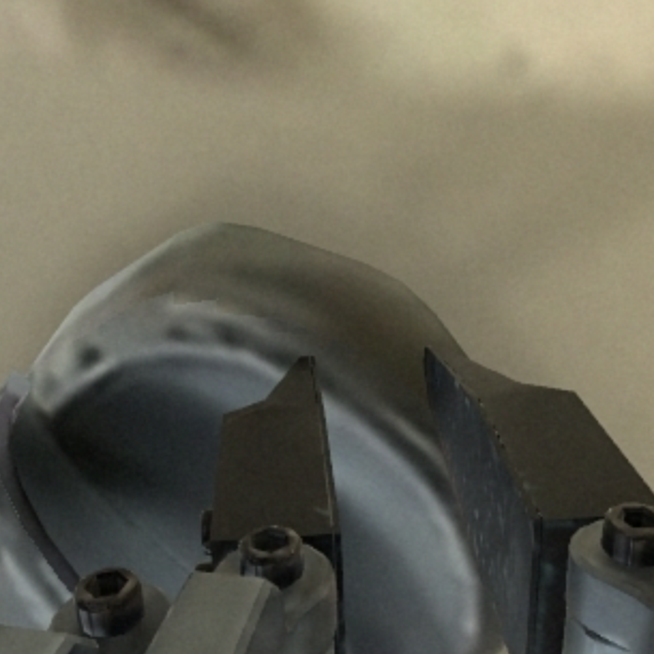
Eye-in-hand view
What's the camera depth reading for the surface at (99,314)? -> 14.4 cm
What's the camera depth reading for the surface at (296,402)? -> 10.4 cm
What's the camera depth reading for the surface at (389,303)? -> 13.9 cm
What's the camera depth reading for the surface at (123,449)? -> 15.6 cm
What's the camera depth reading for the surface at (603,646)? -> 7.0 cm
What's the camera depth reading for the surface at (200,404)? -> 14.3 cm
